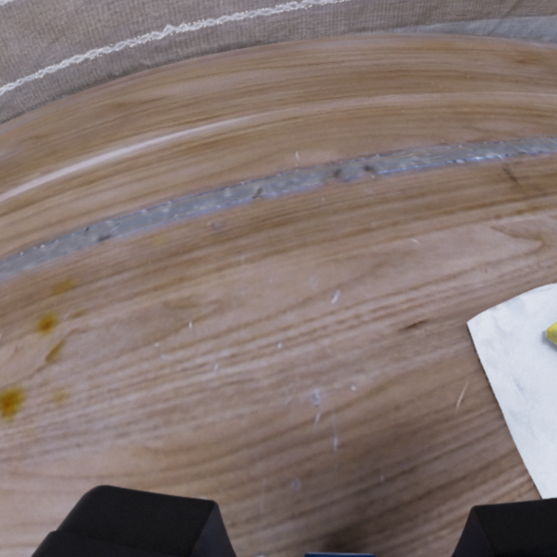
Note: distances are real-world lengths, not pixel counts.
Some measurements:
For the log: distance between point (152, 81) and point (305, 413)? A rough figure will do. About 40 cm
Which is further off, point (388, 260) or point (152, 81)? Point (152, 81)
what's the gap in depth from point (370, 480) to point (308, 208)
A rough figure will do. About 11 cm
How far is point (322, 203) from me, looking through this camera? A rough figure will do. About 28 cm
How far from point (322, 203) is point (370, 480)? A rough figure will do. About 18 cm
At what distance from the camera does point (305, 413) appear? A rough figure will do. About 20 cm
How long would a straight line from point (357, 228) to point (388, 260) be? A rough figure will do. About 3 cm
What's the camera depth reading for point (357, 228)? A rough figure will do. About 27 cm
